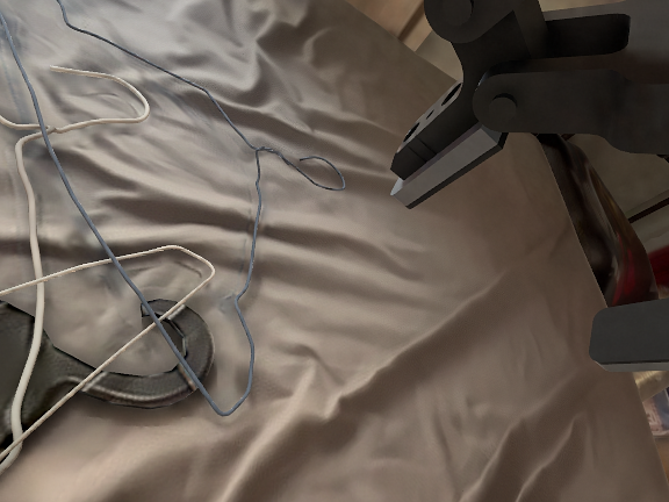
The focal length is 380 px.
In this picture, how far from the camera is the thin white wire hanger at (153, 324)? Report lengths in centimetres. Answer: 24.2
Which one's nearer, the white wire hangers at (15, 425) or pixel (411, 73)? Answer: white wire hangers at (15, 425)
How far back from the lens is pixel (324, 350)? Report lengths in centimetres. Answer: 29.9
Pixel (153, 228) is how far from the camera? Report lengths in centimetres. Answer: 28.3
